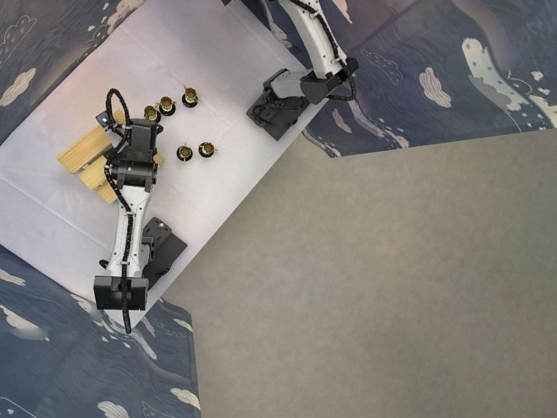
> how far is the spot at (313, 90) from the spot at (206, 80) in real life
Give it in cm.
47.1
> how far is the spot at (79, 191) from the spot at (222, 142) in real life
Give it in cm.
43.6
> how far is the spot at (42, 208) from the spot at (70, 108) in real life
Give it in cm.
29.3
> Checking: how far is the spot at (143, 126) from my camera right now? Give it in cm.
80.5
